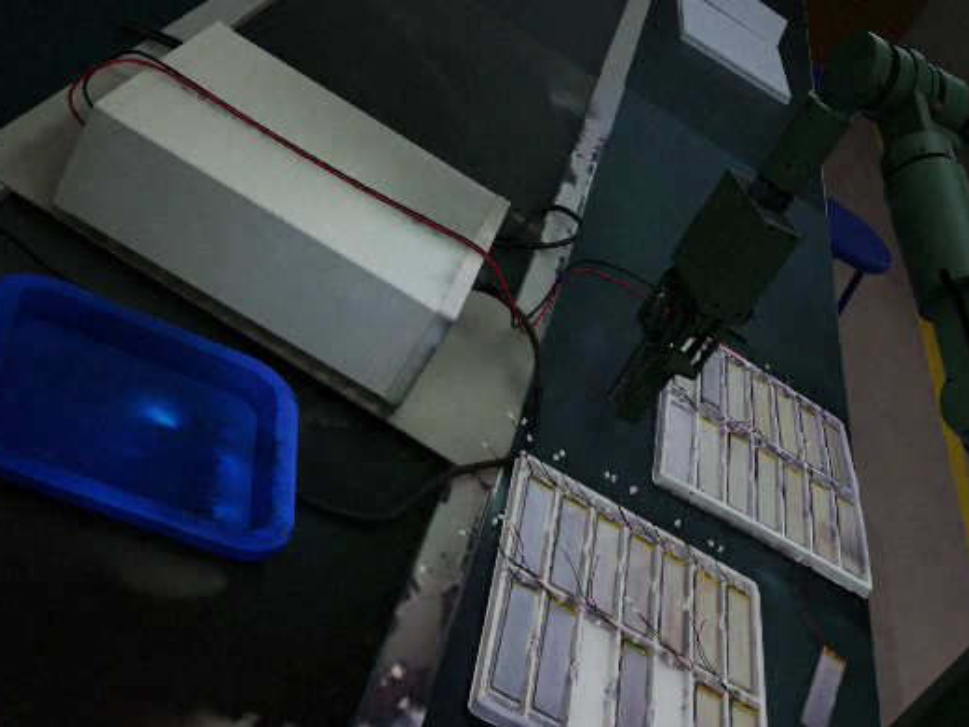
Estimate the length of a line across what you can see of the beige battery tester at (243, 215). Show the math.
Real size ≈ 31.8 cm
Edge pixels: (85, 123), (446, 335)
Apparent size = √((446 − 85)² + (335 − 123)²) = 419 px
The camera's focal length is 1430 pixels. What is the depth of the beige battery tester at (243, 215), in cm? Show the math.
Depth = focal length × real size / apparent size = 1430 × 31.8 / 419 = 108.5 cm
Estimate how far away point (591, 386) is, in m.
1.42
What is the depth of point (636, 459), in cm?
135.9
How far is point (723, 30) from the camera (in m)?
2.86
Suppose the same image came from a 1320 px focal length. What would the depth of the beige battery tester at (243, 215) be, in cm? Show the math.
Depth = focal length × real size / apparent size = 1320 × 31.8 / 419 = 100.2 cm
